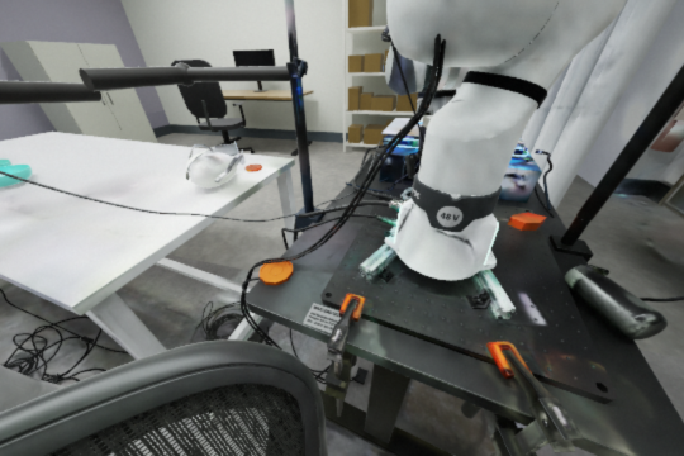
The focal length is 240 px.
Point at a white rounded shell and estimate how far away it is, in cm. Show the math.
Position in the image: (210, 176)
Opposite edges: (186, 167), (245, 163)
Size in the image = √((245 - 186)² + (167 - 163)²) = 59 px
Physical size ≈ 17.2 cm
Distance = focal length · physical size / size in the image = 240 · 17.2 / 59 = 70.0 cm
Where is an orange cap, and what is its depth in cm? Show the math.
Position in the image: (266, 271)
Opposite edges: (259, 275), (292, 271)
Size in the image = √((292 - 259)² + (275 - 271)²) = 33 px
Physical size ≈ 6.0 cm
Distance = focal length · physical size / size in the image = 240 · 6.0 / 33 = 43.6 cm
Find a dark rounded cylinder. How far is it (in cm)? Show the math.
Position in the image: (597, 283)
Opposite edges: (602, 317), (625, 288)
Size in the image = √((625 - 602)² + (317 - 288)²) = 37 px
Physical size ≈ 5.3 cm
Distance = focal length · physical size / size in the image = 240 · 5.3 / 37 = 34.4 cm
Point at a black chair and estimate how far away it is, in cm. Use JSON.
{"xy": [127, 399], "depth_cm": 12.3}
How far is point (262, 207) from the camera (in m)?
2.162
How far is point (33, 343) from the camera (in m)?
1.110
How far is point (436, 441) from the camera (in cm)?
81.7
